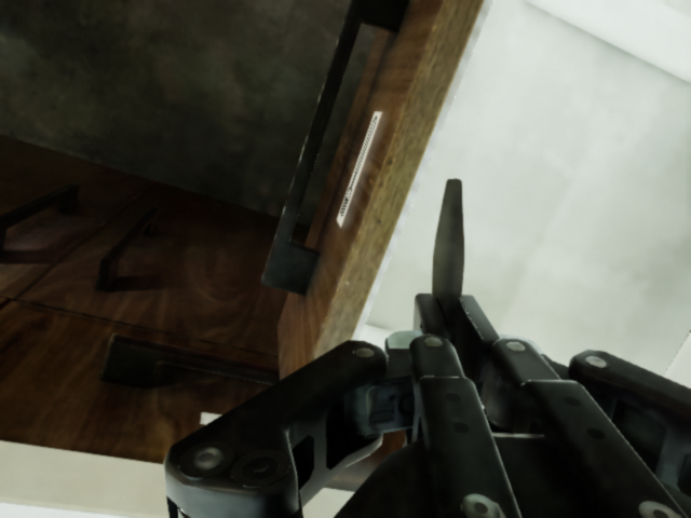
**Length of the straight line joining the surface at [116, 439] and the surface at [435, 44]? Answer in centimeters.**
It's about 29.5 centimeters.

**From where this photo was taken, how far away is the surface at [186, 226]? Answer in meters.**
Estimated at 0.709 meters.

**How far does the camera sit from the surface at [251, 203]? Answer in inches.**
41.5 inches, roughly.

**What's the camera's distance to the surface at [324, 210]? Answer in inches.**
The depth is 14.2 inches.

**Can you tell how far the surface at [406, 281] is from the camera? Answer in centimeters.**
38.0 centimeters from the camera.

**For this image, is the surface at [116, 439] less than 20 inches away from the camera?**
Yep

